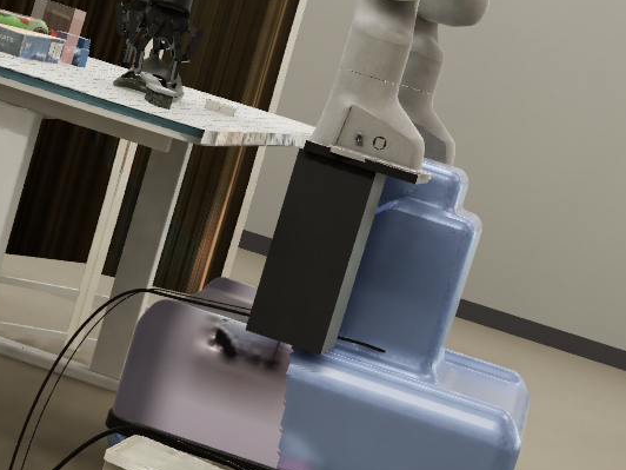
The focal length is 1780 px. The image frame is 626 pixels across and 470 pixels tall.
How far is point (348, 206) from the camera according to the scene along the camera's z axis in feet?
10.031

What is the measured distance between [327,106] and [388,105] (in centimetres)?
10.9

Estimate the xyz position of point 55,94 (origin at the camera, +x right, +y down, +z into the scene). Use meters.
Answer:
(-0.402, -0.219, 2.790)

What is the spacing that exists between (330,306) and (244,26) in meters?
1.527

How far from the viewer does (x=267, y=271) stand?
10.134 ft

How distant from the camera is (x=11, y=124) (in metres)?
2.869

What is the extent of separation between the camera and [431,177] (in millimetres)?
3254

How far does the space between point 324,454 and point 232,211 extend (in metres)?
1.490

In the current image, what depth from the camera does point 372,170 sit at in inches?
119.36

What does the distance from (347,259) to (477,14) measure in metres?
0.691

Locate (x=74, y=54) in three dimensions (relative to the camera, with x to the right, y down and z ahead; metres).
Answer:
(-0.465, -0.351, 3.488)

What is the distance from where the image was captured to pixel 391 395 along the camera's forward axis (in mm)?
3098

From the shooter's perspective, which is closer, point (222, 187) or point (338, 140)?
point (338, 140)

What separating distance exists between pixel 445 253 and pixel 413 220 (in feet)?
0.273

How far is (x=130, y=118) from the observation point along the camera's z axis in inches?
109.11

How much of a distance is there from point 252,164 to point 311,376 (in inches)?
57.88

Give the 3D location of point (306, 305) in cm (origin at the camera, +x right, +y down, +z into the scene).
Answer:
(-1.1, 12.2, 307.9)

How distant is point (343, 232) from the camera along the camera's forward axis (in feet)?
10.044

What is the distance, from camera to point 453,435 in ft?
10.091
